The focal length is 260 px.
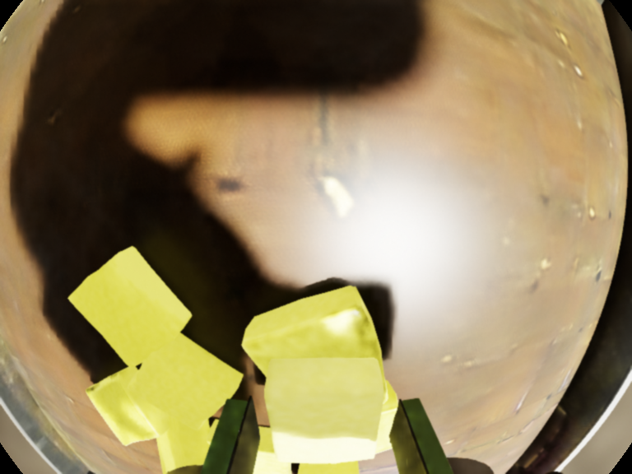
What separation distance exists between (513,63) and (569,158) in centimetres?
5.8

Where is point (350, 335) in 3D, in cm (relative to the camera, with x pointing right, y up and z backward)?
(1.1, -3.2, -7.9)

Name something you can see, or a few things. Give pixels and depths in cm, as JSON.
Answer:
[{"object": "pale yellow block", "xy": [313, 413], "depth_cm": 6.6}]

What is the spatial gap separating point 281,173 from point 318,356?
0.209ft

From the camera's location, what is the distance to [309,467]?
0.11 meters

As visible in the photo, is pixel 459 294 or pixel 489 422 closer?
pixel 459 294

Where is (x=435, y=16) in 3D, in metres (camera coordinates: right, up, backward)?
(0.051, 0.094, -0.074)

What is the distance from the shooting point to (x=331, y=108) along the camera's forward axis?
0.08m

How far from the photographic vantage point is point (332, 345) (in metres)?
0.08

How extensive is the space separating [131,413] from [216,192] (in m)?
0.12

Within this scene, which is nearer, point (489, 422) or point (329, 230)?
point (329, 230)

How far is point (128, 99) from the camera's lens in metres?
0.08

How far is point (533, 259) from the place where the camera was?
0.314 feet

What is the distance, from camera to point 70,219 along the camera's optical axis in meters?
0.09

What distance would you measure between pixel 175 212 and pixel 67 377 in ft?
0.56

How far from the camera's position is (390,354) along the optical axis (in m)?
0.10

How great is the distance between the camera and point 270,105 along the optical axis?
0.272ft
